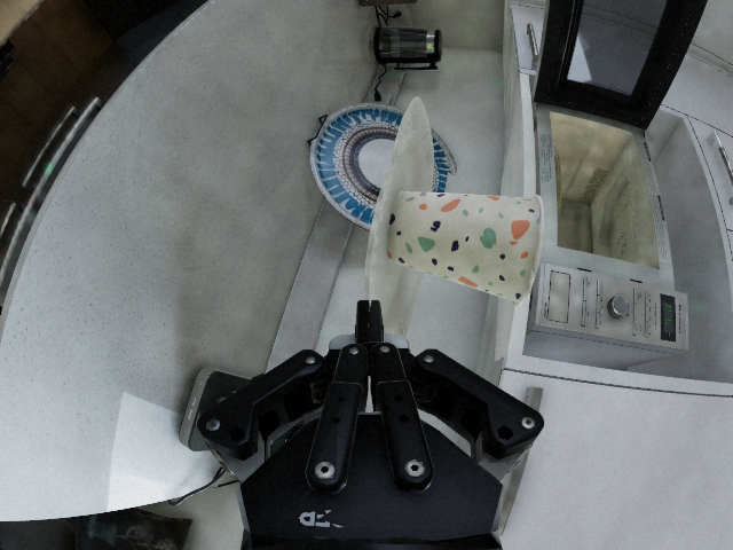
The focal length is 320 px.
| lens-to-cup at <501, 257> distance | 205mm |
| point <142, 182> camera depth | 366mm |
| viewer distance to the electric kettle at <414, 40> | 937mm |
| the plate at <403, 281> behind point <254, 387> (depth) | 214mm |
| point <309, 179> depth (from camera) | 825mm |
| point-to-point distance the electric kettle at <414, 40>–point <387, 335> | 1185mm |
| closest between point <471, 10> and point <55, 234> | point <55, 234> |
